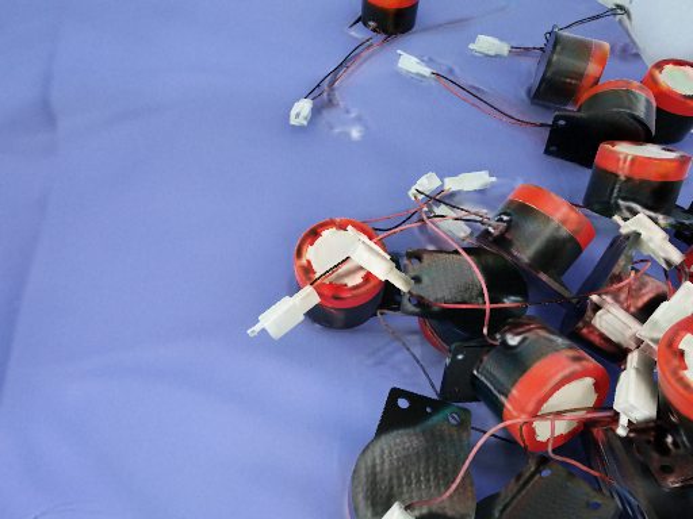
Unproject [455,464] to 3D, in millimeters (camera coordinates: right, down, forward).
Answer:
(48, 90, 204)

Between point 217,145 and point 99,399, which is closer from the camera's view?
point 99,399

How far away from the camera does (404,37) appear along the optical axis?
0.432 meters

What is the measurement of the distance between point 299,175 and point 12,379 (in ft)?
0.701

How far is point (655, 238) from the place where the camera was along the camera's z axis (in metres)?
0.242

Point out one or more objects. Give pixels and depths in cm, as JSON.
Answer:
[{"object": "cable connector", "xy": [305, 111], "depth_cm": 34.5}, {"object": "horn", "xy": [605, 118], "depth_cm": 31.7}]

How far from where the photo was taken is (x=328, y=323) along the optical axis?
272 millimetres

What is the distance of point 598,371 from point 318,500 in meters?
0.147

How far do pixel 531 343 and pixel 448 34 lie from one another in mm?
333

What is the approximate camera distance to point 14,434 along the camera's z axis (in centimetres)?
24.2

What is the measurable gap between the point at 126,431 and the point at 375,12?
385 millimetres

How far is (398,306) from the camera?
282 millimetres

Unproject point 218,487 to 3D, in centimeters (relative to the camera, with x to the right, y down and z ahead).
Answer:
(-6.4, 11.4, 23.3)

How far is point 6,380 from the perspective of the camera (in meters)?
0.256

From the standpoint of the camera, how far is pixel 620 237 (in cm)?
26.4

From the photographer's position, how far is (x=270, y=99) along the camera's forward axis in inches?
15.04

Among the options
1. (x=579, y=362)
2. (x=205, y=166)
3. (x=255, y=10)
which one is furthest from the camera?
(x=255, y=10)

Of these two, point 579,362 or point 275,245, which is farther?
point 275,245
